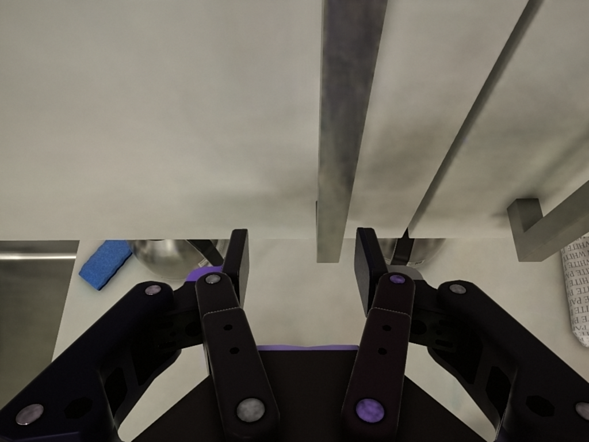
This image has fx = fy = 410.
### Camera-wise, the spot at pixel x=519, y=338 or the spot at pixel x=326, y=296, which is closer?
spot at pixel x=519, y=338

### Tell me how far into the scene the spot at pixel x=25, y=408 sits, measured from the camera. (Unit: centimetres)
9

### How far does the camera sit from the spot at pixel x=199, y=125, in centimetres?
16

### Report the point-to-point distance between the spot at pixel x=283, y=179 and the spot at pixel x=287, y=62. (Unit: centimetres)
8

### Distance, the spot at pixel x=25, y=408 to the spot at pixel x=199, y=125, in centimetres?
11

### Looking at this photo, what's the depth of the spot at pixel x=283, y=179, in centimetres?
20

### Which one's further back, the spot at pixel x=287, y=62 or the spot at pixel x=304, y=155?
spot at pixel x=304, y=155

